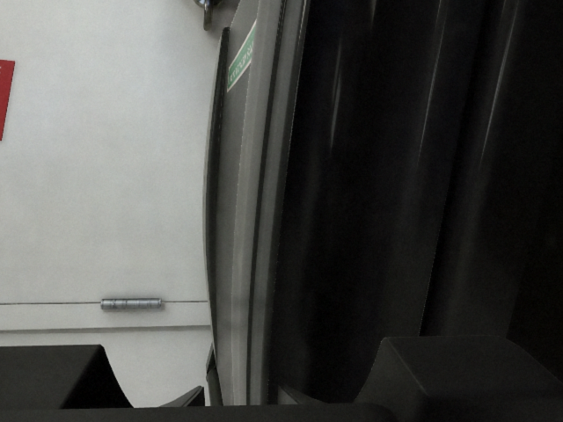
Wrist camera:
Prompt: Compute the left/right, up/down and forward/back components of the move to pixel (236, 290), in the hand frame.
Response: 0.2 cm to the left; 1.4 cm up; 6.1 cm forward.

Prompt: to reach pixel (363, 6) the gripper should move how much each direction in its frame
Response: 5.2 cm to the right; 16.3 cm up; 4.9 cm forward.

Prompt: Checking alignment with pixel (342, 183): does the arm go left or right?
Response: Right.

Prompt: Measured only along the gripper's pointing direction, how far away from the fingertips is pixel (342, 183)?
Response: About 3.4 cm.

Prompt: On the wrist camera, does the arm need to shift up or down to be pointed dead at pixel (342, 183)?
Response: Up.

